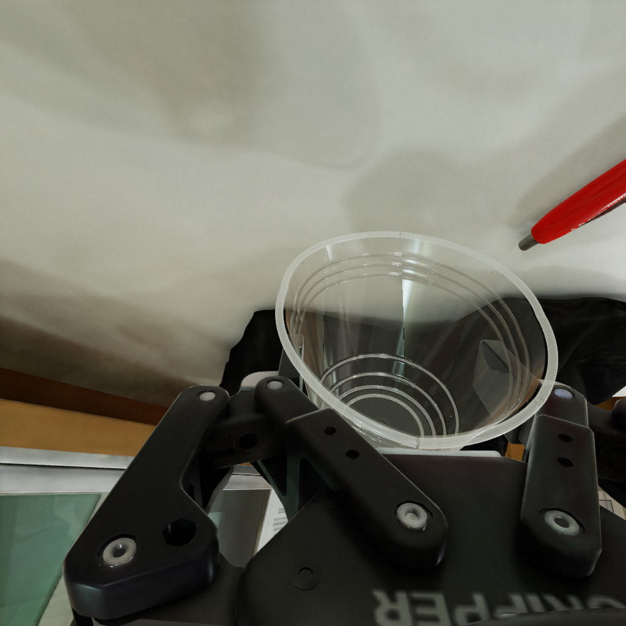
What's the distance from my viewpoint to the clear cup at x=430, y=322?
7.0 inches from the camera.
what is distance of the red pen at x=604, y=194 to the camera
Roughly 6.2 inches.
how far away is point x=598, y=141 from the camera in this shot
I'd estimate 5.8 inches.
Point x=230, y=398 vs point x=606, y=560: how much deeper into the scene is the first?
My estimate is 2.0 inches.
